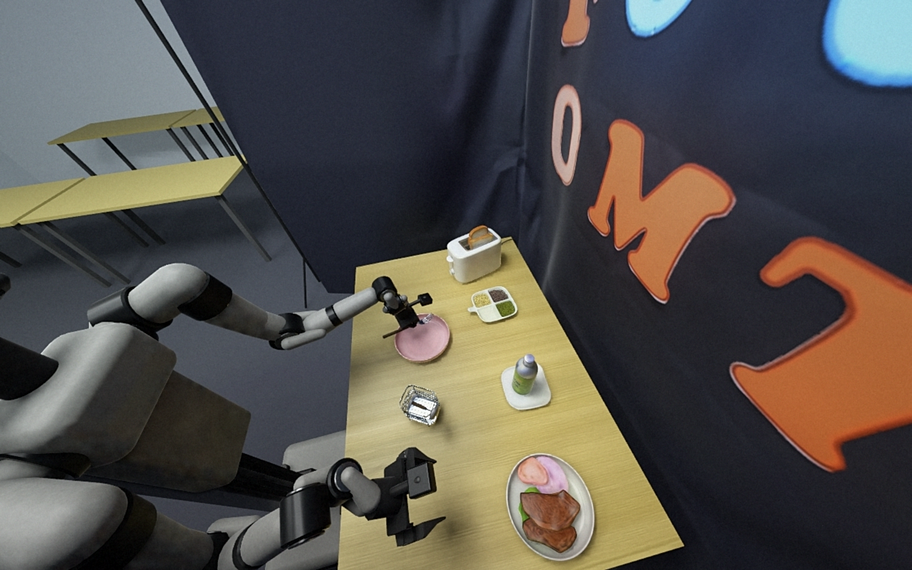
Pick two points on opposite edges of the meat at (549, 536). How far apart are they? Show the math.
Real size ≈ 11.3 cm
Edges: (523, 531), (574, 541)
Size in pixels = √((574 − 523)² + (541 − 531)²) = 52 px
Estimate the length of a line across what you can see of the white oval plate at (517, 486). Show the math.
Real size ≈ 20.3 cm
Edges: (513, 525), (586, 488)
Size in pixels = √((586 − 513)² + (525 − 488)²) = 82 px
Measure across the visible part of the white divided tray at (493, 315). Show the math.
Real size ≈ 18.6 cm
Edges: (468, 311), (512, 298)
Size in pixels = √((512 − 468)² + (311 − 298)²) = 46 px
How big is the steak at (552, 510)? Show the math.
Real size ≈ 13.1 cm
Edges: (524, 512), (579, 509)
Size in pixels = √((579 − 524)² + (512 − 509)²) = 55 px
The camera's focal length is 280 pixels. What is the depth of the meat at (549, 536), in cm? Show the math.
Distance = focal length × real size / size in pixels = 280 × 11.3 / 52 = 60.8 cm
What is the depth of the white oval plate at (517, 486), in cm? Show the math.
Distance = focal length × real size / size in pixels = 280 × 20.3 / 82 = 69.3 cm
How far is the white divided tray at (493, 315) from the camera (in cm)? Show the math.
Distance = focal length × real size / size in pixels = 280 × 18.6 / 46 = 113.2 cm
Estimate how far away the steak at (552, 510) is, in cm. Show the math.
Distance = focal length × real size / size in pixels = 280 × 13.1 / 55 = 66.7 cm
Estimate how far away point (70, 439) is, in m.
0.371
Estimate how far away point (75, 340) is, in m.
0.436
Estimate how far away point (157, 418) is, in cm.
50.6
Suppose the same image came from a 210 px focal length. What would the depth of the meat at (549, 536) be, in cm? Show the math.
Distance = focal length × real size / size in pixels = 210 × 11.3 / 52 = 45.6 cm
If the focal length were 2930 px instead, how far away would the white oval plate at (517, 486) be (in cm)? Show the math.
Distance = focal length × real size / size in pixels = 2930 × 20.3 / 82 = 725.4 cm
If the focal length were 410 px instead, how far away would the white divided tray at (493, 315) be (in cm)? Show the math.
Distance = focal length × real size / size in pixels = 410 × 18.6 / 46 = 165.8 cm
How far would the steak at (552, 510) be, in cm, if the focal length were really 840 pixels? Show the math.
Distance = focal length × real size / size in pixels = 840 × 13.1 / 55 = 200.1 cm
